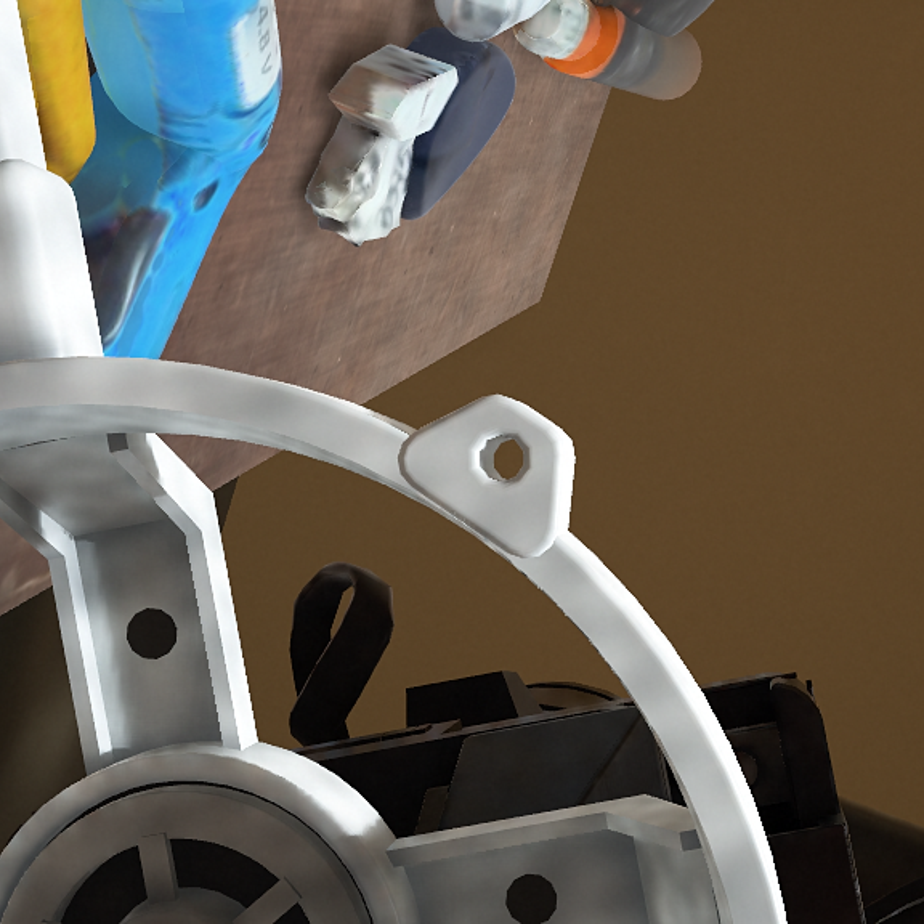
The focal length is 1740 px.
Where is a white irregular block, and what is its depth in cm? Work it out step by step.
Pixel: (368, 143)
Edge pixels: (333, 232), (409, 51)
Apparent size = √((409 - 333)² + (232 - 51)²) = 196 px
True size ≈ 8.8 cm
Distance from the camera = focal length · true size / apparent size = 1740 · 8.8 / 196 = 78.1 cm
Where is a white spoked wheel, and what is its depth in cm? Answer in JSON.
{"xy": [194, 746], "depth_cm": 13.1}
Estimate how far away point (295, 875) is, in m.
0.126
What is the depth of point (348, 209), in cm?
75.7
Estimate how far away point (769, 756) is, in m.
0.209
